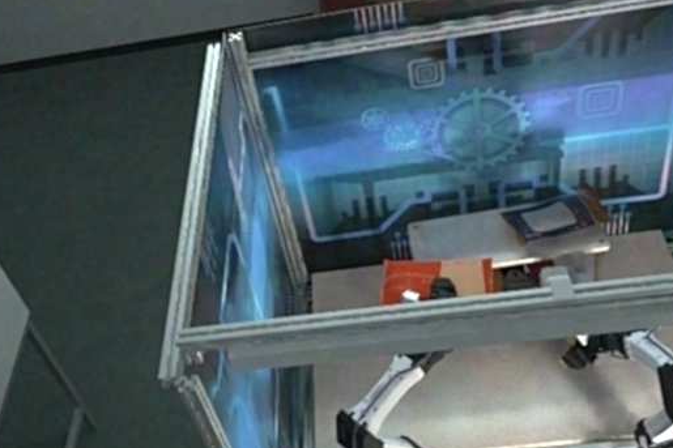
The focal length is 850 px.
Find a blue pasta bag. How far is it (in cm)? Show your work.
Pixel: (528, 229)
Edge pixels: (515, 231), (599, 202)
Apparent span = sqrt((599 - 515)^2 + (231 - 202)^2) = 89 px
True span ≈ 24.0 cm
Distance from the camera = focal length * true span / apparent span = 850 * 24.0 / 89 = 229.2 cm
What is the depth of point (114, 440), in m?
3.420
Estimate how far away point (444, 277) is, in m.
2.051
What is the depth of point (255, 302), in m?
2.106
